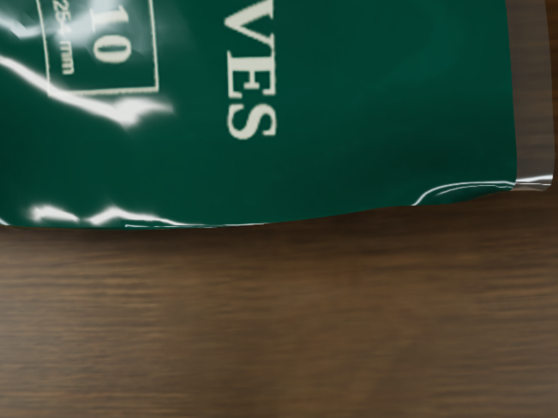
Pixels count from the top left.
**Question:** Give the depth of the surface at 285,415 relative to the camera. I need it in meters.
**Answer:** about 0.144m

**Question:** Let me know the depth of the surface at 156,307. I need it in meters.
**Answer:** about 0.147m

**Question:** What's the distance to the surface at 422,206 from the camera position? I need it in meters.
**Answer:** about 0.151m

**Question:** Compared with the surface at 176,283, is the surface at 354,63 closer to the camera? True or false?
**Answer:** true

